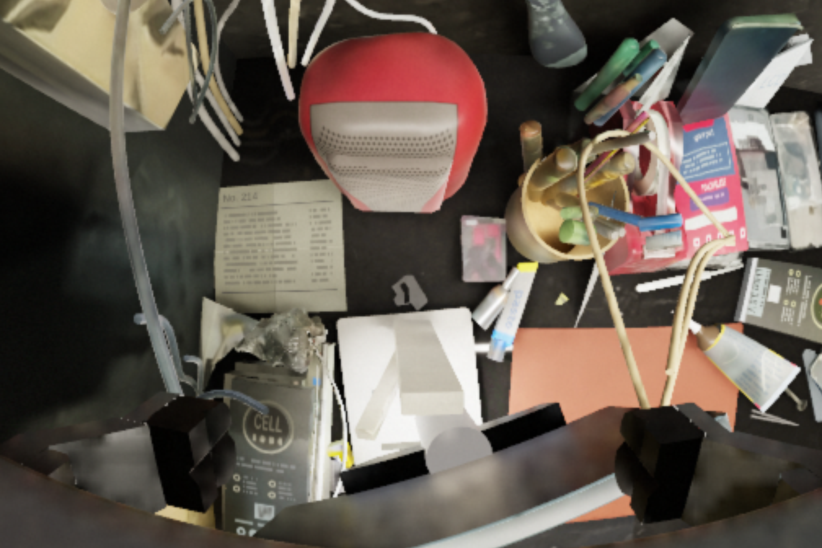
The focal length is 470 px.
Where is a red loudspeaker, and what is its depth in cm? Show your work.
Location: (382, 132)
Opposite edges: (298, 121), (486, 121)
Apparent size = 486 - 298 = 188 px
True size ≈ 12.4 cm
Distance from the camera = focal length × true size / apparent size = 470 × 12.4 / 188 = 31.0 cm
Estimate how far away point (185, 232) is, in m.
0.38
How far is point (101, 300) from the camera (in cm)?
25.9
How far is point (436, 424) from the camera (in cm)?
24.7
